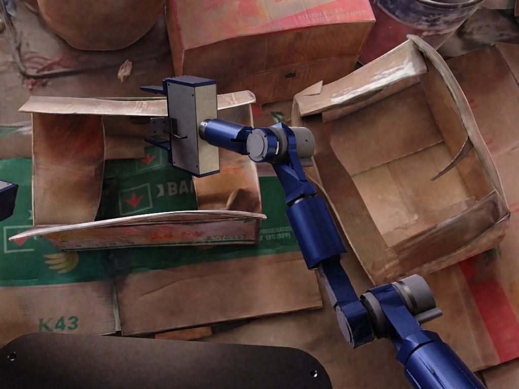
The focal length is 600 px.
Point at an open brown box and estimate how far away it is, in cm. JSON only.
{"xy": [432, 203], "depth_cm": 135.2}
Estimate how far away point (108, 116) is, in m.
1.271
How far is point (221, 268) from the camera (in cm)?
129.5
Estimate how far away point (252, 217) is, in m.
0.994
